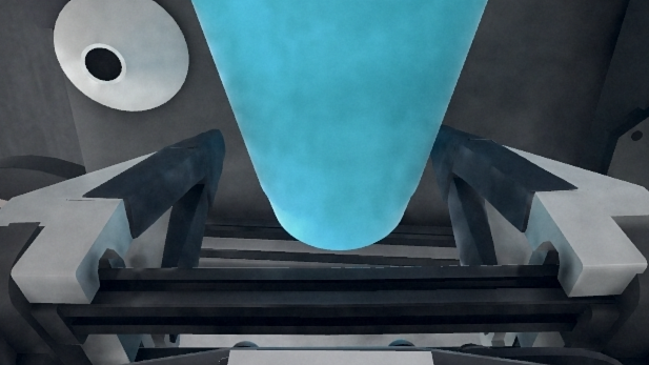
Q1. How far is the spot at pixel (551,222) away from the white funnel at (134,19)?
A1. 16.7 cm

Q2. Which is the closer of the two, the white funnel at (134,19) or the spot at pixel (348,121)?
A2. the spot at pixel (348,121)

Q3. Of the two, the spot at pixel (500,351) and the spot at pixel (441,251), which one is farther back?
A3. the spot at pixel (441,251)

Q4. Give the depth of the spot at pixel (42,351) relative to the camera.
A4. 9.2 cm

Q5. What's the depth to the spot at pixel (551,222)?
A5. 8.7 cm

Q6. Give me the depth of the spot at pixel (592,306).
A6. 8.4 cm

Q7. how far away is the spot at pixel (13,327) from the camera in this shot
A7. 8.6 cm

